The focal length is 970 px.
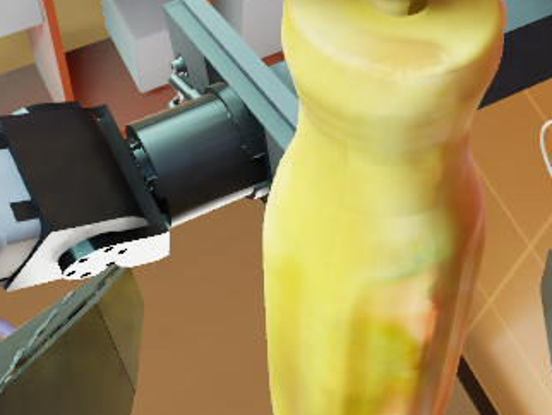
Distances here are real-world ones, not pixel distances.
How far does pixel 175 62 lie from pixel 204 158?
0.379 ft

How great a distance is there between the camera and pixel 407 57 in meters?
0.10

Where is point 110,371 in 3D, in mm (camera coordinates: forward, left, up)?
(135, 22, -22)

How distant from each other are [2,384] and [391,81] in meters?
0.05

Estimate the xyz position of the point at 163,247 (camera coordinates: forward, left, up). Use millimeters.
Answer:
(539, 60, -21)

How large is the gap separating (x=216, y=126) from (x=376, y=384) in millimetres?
397

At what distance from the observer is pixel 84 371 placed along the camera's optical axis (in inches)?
4.90

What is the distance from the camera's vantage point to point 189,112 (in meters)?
0.54

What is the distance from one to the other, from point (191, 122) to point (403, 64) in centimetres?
43.8

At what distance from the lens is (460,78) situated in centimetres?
10.0

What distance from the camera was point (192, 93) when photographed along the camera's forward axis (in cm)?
58.3

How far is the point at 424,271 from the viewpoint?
12.3 cm

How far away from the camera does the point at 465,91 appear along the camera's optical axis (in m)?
0.10

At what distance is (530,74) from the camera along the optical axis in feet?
2.01

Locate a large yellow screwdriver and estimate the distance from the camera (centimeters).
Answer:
[367,74], 9.9 centimeters
